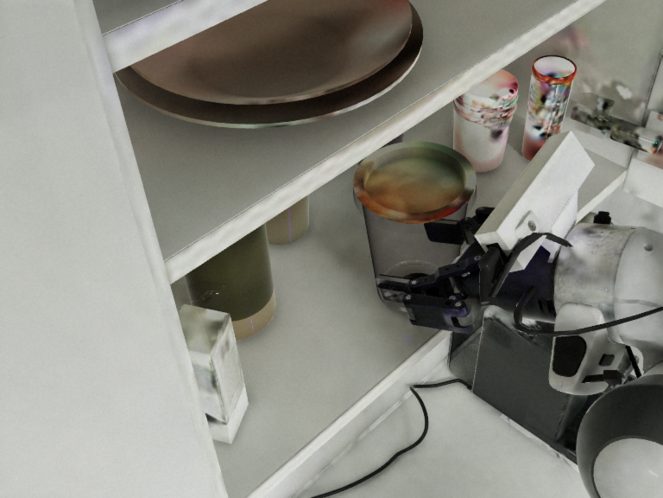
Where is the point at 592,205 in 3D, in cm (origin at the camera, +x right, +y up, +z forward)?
(28.0, 4.7, 82.2)

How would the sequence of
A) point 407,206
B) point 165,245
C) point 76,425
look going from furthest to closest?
point 407,206 → point 165,245 → point 76,425

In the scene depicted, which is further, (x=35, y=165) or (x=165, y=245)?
(x=165, y=245)

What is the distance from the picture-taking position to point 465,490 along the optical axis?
4.295 ft

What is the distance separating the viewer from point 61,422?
36.3 centimetres

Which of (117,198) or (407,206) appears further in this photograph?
(407,206)

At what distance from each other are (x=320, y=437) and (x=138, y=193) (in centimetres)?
33.6

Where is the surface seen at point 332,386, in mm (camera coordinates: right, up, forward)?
(1, -117, 656)

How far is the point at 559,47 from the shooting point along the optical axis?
2.714ft

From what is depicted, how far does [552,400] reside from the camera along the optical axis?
4.195 ft

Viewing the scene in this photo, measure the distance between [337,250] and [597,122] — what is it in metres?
0.312

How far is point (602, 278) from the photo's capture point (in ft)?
1.772

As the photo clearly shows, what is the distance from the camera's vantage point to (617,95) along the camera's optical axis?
806 mm

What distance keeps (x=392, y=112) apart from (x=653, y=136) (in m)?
0.409

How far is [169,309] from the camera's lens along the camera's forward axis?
0.412m

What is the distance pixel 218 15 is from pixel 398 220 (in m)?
0.284

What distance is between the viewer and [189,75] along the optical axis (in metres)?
0.519
